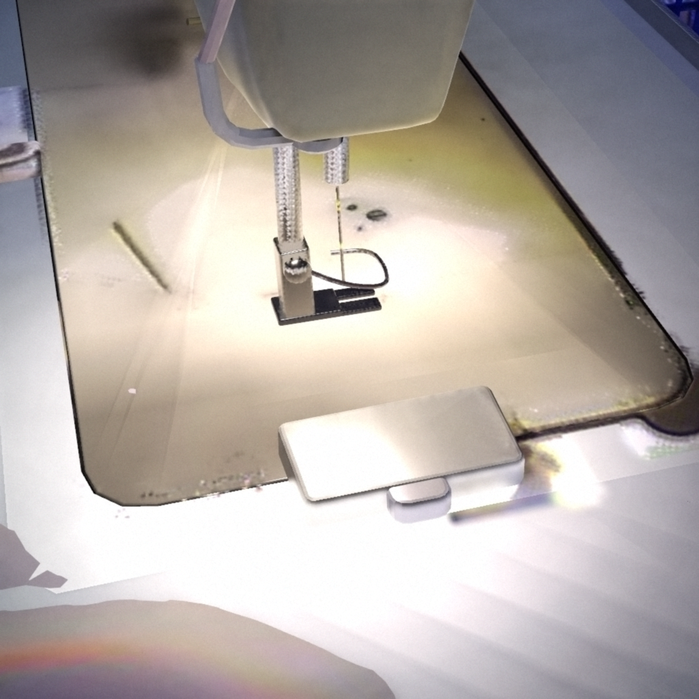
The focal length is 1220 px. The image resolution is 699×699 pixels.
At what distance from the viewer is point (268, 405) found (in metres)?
0.337

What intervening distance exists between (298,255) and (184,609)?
109 mm

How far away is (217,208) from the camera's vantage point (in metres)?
0.414

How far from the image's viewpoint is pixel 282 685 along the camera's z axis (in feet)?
0.847

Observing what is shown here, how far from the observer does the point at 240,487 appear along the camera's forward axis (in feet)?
1.028

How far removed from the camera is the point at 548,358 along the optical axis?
13.87 inches

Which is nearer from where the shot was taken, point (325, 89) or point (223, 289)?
point (325, 89)

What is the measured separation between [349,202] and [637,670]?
20.1 centimetres

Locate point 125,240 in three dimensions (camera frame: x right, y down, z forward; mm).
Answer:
(-73, -36, 399)

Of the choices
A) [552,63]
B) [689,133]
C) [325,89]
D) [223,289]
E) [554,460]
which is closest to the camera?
[325,89]

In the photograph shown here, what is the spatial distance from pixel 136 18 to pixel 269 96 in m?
0.261

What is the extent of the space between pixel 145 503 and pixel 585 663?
11.5 cm

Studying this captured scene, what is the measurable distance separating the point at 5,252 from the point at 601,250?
19.3cm

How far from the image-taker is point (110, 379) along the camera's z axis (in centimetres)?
34.6

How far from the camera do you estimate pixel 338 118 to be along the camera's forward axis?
0.298 metres

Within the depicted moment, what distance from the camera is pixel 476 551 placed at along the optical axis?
11.66 inches

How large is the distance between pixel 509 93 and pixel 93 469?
0.242m

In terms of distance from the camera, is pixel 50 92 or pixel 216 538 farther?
pixel 50 92

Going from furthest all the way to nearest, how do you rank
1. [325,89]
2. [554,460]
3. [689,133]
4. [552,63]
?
1. [552,63]
2. [689,133]
3. [554,460]
4. [325,89]

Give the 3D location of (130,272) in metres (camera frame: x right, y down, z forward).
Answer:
(-0.069, -0.024, 0.386)

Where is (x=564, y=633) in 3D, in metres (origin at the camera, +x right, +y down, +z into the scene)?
(0.049, 0.065, 0.277)

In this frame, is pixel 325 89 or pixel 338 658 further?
pixel 325 89

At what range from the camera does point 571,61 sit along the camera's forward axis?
1.630 feet
